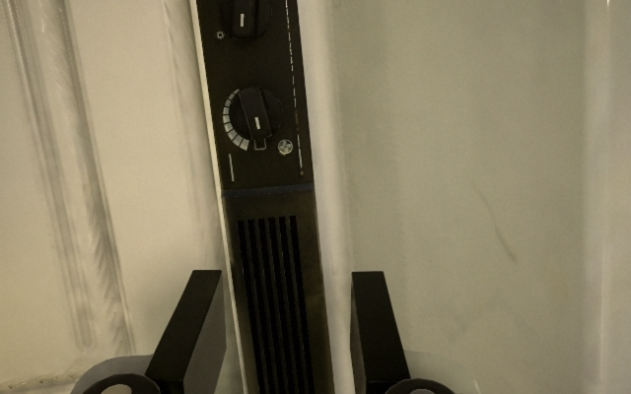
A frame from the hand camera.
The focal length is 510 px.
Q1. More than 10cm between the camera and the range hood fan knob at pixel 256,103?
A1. Yes

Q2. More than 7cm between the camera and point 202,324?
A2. Yes

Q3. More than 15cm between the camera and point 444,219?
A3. Yes

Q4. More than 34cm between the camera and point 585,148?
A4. No

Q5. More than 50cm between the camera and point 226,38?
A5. No

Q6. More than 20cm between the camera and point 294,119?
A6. Yes

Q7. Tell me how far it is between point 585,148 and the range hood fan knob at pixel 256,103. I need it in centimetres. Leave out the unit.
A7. 16.0

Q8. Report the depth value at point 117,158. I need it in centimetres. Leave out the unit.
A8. 27.5

